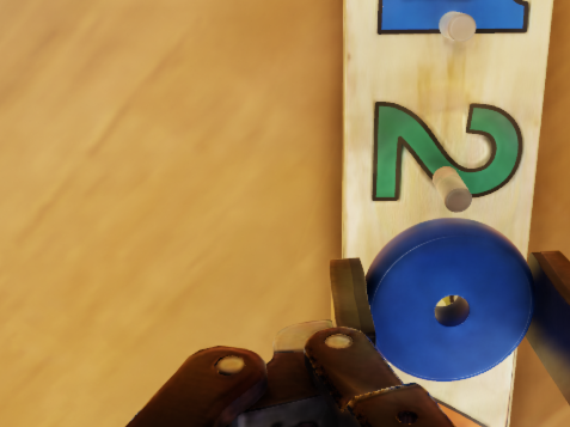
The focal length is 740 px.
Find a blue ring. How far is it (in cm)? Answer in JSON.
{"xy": [405, 303], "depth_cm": 16.1}
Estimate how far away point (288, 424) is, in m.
0.122
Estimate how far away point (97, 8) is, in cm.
20.0
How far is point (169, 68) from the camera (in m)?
0.207
